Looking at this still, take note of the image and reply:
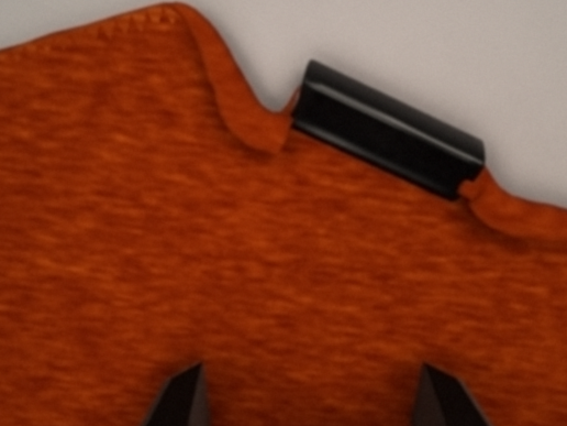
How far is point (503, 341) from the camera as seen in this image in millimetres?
127

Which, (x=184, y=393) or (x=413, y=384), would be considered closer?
(x=184, y=393)

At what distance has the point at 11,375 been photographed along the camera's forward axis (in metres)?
0.130

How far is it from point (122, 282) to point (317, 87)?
72 millimetres

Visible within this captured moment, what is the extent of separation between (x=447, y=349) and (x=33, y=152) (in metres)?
0.123

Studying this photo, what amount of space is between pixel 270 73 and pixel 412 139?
40 mm

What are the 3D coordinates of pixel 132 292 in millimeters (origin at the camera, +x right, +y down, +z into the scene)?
(-41, 21, 126)

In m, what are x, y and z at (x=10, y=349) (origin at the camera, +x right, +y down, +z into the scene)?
(-0.075, 0.038, 0.129)

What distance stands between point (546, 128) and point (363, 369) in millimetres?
81

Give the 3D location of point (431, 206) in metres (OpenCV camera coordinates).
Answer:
(0.039, -0.002, 0.122)

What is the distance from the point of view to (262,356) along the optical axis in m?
0.129

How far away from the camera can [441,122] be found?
0.114m

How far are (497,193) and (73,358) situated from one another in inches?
4.76

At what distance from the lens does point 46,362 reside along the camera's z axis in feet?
0.424

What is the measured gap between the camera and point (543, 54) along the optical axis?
0.119 metres

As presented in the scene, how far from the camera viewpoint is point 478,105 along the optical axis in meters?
0.121

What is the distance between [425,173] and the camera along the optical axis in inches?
4.60

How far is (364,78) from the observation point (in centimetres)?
12.0

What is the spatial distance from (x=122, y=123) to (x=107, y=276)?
0.134 ft
